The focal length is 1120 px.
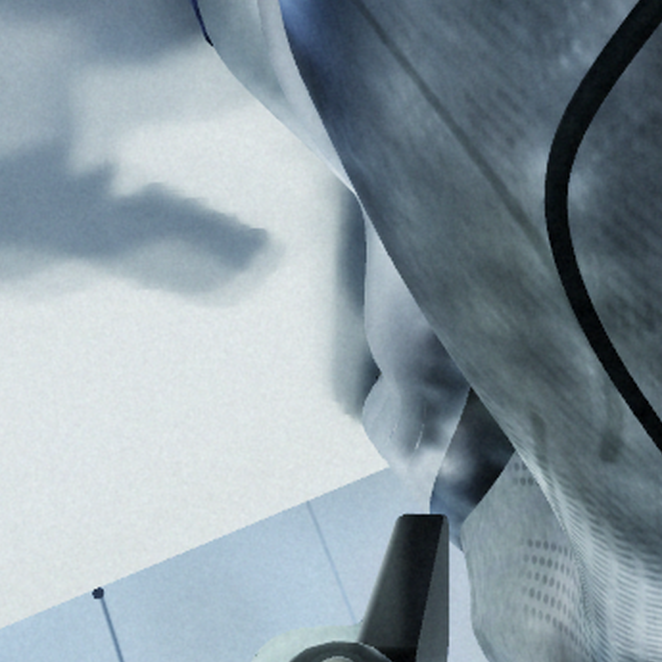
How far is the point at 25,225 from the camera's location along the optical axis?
0.476 ft

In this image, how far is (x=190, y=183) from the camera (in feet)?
0.491

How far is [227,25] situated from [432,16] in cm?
4.3

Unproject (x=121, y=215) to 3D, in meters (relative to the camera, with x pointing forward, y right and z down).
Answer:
(0.151, -0.027, -0.015)

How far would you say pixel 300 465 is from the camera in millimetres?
279

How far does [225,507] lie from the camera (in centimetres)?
28.6

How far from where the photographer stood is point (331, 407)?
250mm

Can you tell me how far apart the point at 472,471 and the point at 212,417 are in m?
0.056

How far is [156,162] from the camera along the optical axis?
0.469 ft

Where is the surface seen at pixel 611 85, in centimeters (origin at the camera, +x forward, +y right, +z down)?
(6.7, 1.7, -1.5)

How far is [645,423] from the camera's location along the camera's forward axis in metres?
0.089

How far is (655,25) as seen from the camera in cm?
6.2

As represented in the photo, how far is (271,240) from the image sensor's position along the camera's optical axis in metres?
0.172

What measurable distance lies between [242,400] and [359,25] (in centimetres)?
14.7

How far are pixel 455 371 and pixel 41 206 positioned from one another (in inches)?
2.88

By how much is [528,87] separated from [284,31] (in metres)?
0.036

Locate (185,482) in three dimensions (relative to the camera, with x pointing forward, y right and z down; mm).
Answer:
(257, -32, 34)
